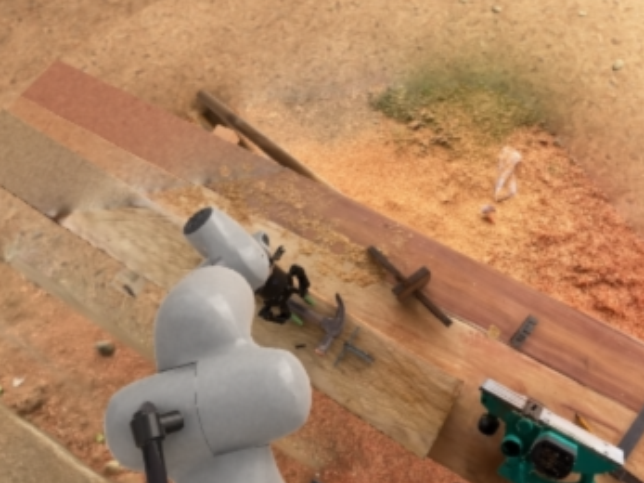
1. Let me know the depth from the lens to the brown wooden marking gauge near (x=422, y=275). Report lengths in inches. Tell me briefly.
47.9 in from the camera.
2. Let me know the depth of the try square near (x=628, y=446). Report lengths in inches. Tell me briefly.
39.2 in from the camera.
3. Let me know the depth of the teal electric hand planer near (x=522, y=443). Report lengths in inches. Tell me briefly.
37.8 in from the camera.
